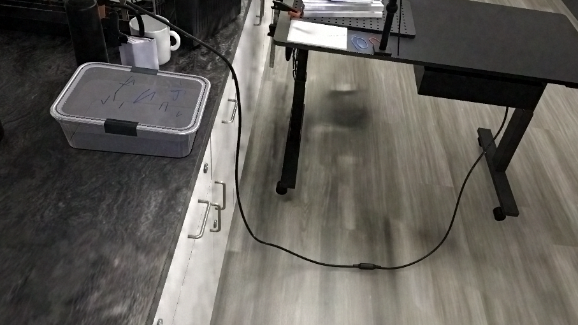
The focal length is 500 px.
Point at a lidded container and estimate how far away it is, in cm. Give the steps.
Location: (168, 103)
Opposite edges: (54, 101), (201, 119)
Apparent size = sqrt((201 - 54)^2 + (119 - 101)^2) = 148 px
Actual size ≈ 26.9 cm
Distance = focal length * actual size / apparent size = 500 * 26.9 / 148 = 90.9 cm
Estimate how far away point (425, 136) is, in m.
2.641
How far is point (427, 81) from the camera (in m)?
1.810
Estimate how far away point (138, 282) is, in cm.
78.3
